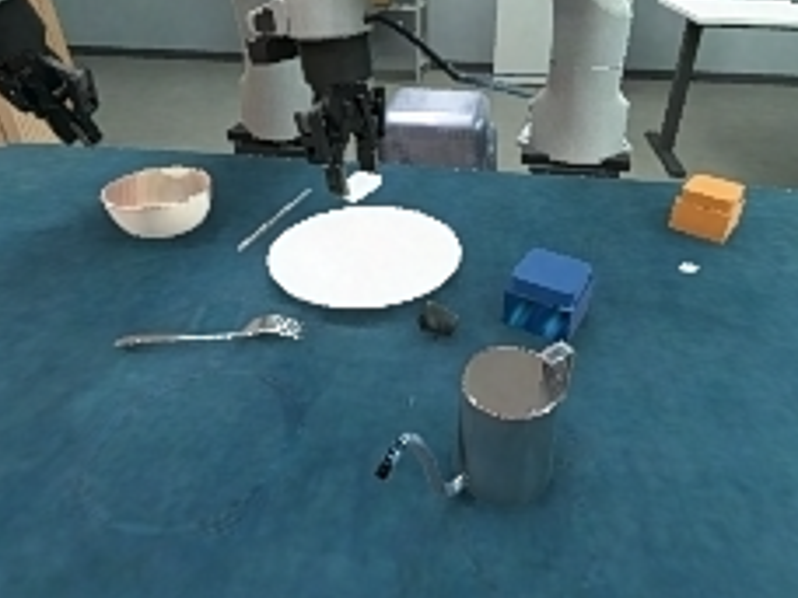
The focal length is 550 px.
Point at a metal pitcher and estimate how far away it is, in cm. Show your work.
Position in the image: (523, 431)
Endpoints: (459, 489), (487, 350)
Size in the image = √((487 − 459)² + (489 − 350)²) = 142 px
True size ≈ 9.2 cm
Depth = focal length × true size ÷ size in the image = 550 × 9.2 ÷ 142 = 35.6 cm
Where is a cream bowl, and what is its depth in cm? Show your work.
Position in the image: (152, 194)
Endpoints: (105, 202), (210, 202)
Size in the image = 210 − 105 = 105 px
True size ≈ 12.5 cm
Depth = focal length × true size ÷ size in the image = 550 × 12.5 ÷ 105 = 65.5 cm
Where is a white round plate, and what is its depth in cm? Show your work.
Position in the image: (369, 250)
Endpoints: (269, 257), (457, 257)
Size in the image = 457 − 269 = 188 px
True size ≈ 20.4 cm
Depth = focal length × true size ÷ size in the image = 550 × 20.4 ÷ 188 = 59.7 cm
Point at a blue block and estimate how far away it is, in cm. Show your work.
Position in the image: (540, 299)
Endpoints: (534, 335), (561, 255)
Size in the image = √((561 − 534)² + (335 − 255)²) = 84 px
True size ≈ 8.0 cm
Depth = focal length × true size ÷ size in the image = 550 × 8.0 ÷ 84 = 52.4 cm
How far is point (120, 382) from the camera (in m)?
0.449
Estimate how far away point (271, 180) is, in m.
0.799
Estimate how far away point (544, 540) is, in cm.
34.1
